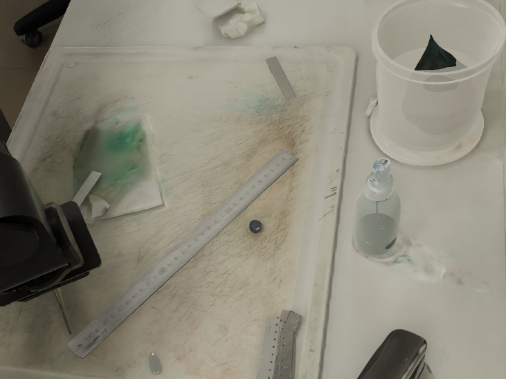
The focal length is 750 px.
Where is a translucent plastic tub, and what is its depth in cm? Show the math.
Position in the image: (473, 37)
Endpoints: (371, 46), (485, 88)
Size in pixels = sqrt((485 - 371)^2 + (88 - 46)^2) = 121 px
Physical size: about 12.2 cm
Depth = focal length * physical size / size in pixels = 750 * 12.2 / 121 = 75.6 cm
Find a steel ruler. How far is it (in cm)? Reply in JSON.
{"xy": [166, 272], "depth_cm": 76.2}
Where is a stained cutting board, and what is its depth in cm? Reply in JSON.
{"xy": [211, 100], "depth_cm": 89.4}
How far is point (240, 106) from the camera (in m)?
0.88
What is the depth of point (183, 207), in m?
0.81
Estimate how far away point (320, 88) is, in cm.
87.7
